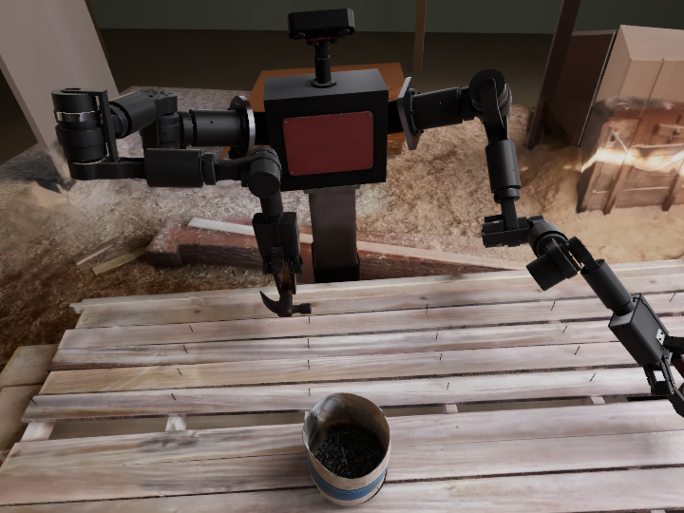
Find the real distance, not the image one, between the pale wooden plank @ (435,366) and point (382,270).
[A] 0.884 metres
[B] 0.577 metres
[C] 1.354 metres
C
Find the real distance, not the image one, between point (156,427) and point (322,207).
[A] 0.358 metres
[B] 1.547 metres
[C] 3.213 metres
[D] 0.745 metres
D
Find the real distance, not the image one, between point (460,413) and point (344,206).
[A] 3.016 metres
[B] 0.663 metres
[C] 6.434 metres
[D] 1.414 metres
B
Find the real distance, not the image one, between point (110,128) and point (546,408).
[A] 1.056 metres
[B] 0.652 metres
A
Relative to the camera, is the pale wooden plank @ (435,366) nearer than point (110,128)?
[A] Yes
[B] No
B
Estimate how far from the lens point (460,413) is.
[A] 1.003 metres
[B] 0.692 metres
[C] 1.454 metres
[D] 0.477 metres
A
